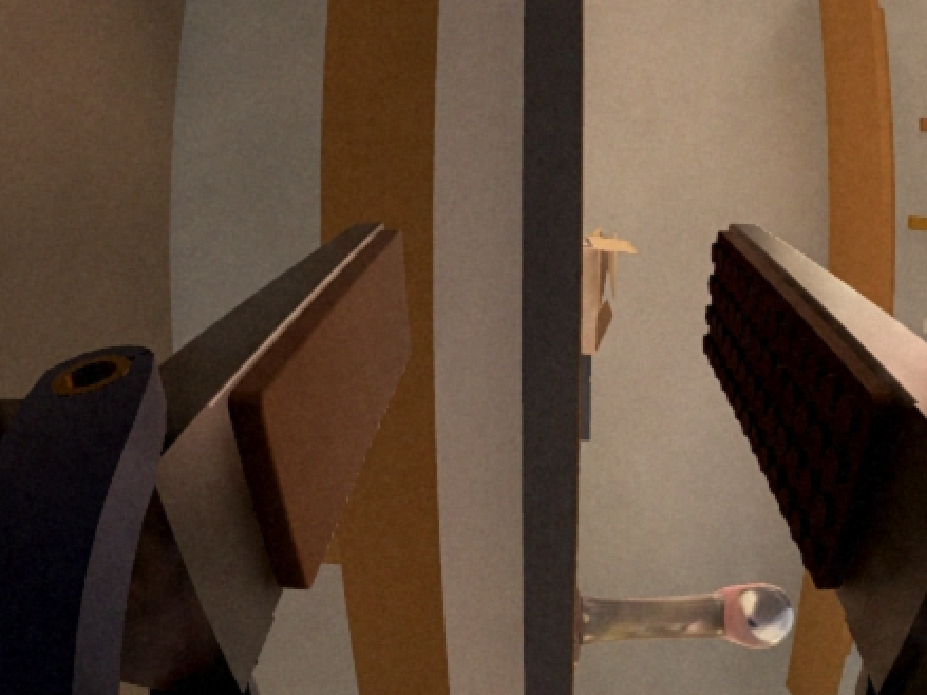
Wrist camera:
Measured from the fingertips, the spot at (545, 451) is 4.1 centimetres away.
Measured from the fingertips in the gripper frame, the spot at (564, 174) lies 0.2 centimetres right, 1.3 centimetres up and 2.9 centimetres forward.
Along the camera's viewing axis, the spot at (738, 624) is 43.1 centimetres out.
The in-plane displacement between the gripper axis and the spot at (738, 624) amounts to 13.0 centimetres right and 31.1 centimetres down.
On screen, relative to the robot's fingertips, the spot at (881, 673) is lower.
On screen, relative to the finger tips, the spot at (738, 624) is lower.
